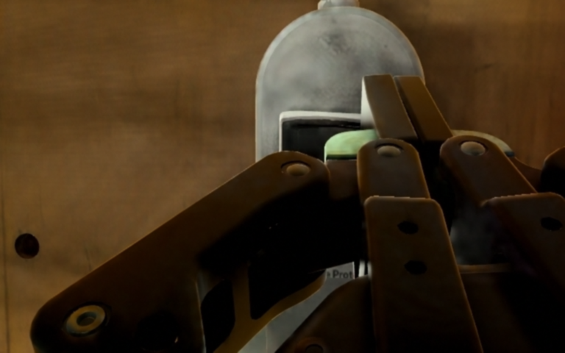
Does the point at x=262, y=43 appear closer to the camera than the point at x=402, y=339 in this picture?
no
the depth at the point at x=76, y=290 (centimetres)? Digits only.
8.5
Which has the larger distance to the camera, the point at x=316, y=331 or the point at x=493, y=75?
point at x=493, y=75
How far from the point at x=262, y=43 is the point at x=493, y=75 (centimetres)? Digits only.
7.6
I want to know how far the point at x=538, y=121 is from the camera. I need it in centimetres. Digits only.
19.7
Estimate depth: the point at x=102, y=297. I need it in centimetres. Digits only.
8.4
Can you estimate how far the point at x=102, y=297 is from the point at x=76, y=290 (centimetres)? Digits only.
0.4
